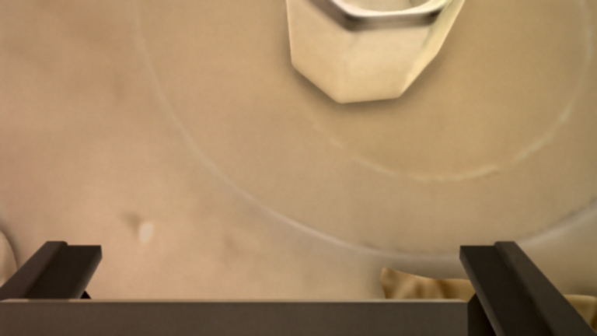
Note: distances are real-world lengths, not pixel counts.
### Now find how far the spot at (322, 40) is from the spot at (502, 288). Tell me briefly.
About 16.2 cm apart.

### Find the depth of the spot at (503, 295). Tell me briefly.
Maybe 13.4 cm.

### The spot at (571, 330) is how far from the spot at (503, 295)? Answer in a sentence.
I get 1.6 cm.

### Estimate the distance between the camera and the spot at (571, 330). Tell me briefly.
Roughly 12.1 cm.

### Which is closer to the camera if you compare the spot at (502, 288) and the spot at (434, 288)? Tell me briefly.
Closer: the spot at (502, 288)

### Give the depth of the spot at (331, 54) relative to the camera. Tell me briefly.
Looks like 28.4 cm.

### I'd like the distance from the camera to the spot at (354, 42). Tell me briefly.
About 26.0 cm.

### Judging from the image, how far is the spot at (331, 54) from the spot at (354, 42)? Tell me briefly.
Approximately 2.5 cm.

